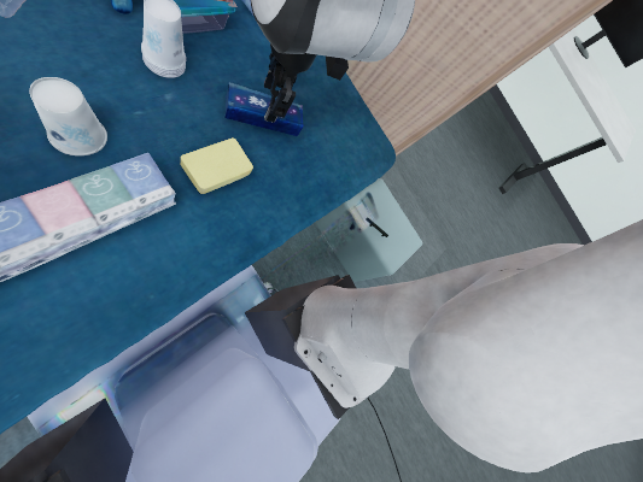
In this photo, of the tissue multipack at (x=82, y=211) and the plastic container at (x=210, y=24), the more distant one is the plastic container.
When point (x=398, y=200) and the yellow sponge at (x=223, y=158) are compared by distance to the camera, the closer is the yellow sponge at (x=223, y=158).
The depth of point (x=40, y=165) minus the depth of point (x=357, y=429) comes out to -94 cm.
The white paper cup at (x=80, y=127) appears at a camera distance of 35 cm.
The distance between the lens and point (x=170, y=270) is 41 cm.
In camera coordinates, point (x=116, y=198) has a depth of 36 cm.
